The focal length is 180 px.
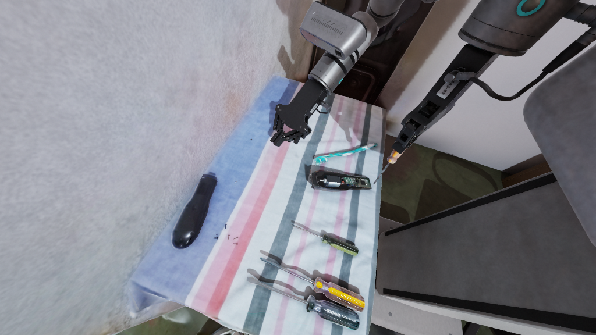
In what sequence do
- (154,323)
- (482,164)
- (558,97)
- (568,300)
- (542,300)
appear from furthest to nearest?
(482,164) → (154,323) → (542,300) → (568,300) → (558,97)

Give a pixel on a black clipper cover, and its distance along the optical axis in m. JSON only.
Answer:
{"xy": [191, 218], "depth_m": 0.318}

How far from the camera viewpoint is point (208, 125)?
0.34 m

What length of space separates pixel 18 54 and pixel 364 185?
449 mm

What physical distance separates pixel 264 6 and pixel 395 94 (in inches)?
42.86

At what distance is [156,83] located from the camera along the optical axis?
0.709 ft

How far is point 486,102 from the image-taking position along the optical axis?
107.5cm

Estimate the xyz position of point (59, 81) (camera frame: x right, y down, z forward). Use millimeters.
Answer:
(-187, -68, 140)

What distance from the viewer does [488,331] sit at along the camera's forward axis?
2.863 feet

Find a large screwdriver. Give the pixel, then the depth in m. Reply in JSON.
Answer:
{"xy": [347, 299], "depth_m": 0.281}

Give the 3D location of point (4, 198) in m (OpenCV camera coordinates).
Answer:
(-0.218, 0.023, 0.133)

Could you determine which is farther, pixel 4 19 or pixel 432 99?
pixel 432 99

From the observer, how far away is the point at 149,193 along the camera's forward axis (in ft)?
0.85

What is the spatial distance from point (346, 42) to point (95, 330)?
1.708 ft

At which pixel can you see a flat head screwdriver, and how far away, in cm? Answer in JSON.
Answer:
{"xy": [332, 313], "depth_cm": 26.9}

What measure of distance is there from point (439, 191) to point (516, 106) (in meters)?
0.63

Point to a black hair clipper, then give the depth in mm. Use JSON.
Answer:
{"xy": [345, 181], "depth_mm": 389}

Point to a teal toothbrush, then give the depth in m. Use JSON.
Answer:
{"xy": [323, 159], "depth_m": 0.420}

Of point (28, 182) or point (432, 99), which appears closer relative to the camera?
point (28, 182)

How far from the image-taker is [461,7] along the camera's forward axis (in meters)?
0.80

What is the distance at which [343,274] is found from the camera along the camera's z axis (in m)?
0.31

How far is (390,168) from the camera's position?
1303mm
